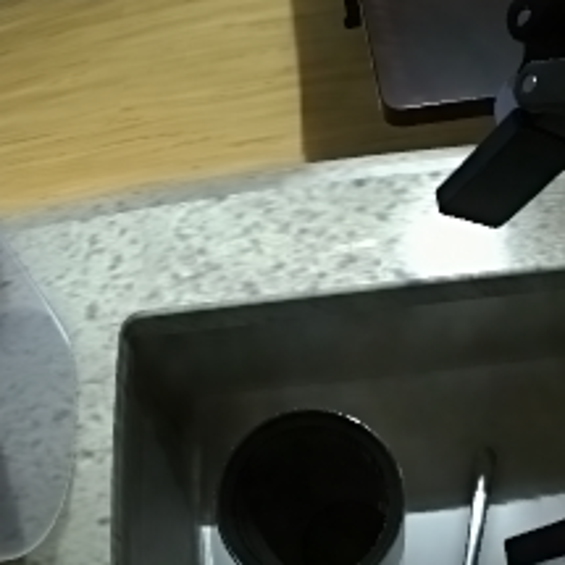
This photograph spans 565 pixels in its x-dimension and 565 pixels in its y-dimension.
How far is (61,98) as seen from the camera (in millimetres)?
1770

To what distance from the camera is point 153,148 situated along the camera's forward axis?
5.252 ft

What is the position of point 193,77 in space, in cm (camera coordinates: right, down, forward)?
(-23.9, -53.2, 169.7)

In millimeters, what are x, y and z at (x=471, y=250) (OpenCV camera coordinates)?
(99, -17, 344)

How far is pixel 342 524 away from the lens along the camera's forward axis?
425 mm

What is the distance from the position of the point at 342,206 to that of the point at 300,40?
1443 mm

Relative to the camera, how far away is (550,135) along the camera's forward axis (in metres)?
0.150

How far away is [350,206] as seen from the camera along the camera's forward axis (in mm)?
371

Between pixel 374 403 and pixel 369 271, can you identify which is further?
pixel 374 403

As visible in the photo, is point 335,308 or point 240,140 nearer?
point 335,308

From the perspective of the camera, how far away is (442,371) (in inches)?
18.49

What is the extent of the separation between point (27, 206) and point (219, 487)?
1488 millimetres

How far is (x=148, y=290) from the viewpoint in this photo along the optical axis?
1.217ft

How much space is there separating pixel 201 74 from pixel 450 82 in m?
1.382

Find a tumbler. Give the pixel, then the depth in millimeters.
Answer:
(335, 508), 431 millimeters

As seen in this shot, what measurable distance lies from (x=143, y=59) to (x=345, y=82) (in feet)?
1.921

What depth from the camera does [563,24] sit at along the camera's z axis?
0.475 feet
